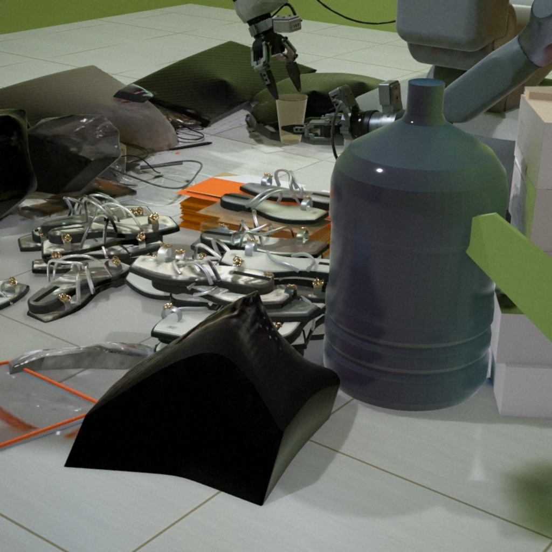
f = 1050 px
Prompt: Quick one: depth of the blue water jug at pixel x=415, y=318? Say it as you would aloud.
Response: one hundred fifty-five centimetres

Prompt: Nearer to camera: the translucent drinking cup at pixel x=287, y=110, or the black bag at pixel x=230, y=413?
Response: the black bag

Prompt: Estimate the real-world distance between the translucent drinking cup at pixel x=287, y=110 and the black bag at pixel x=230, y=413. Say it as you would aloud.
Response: eighty-one centimetres

